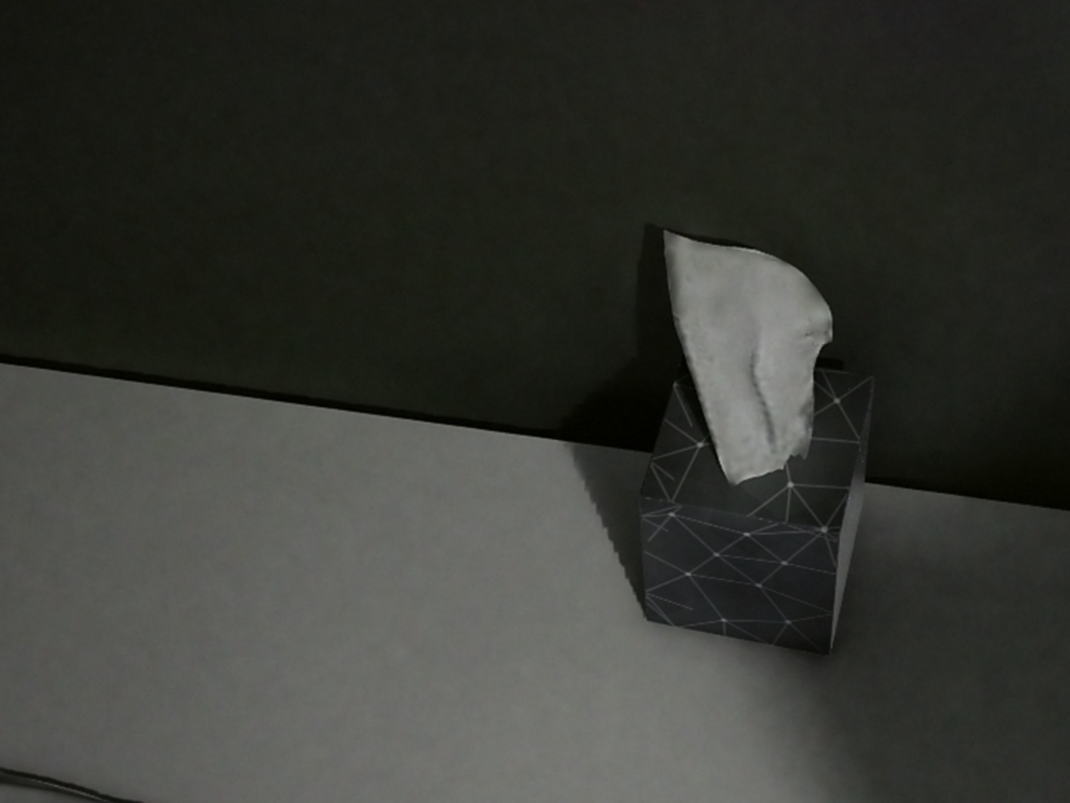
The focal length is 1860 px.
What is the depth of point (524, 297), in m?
1.090
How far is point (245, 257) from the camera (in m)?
1.107
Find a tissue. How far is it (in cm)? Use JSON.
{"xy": [768, 325], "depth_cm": 100.5}
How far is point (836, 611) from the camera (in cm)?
103.8
